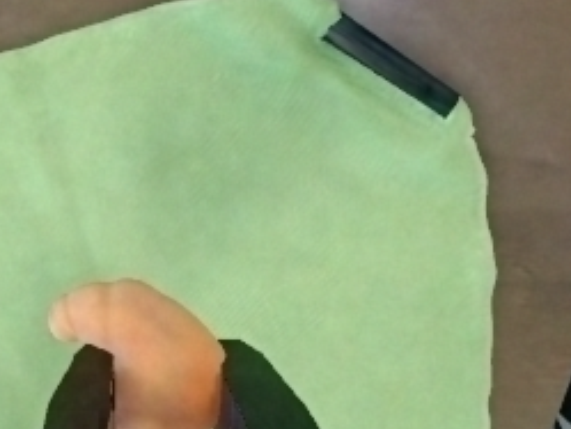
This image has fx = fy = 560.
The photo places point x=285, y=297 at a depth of twenty-three centimetres.
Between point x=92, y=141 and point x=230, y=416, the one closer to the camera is point x=230, y=416.
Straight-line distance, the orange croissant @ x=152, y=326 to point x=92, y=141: nine centimetres.
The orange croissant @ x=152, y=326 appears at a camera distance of thirteen centimetres.
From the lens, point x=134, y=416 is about fourteen centimetres away.
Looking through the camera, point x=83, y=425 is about eleven centimetres away.
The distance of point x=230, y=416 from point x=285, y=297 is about ten centimetres.
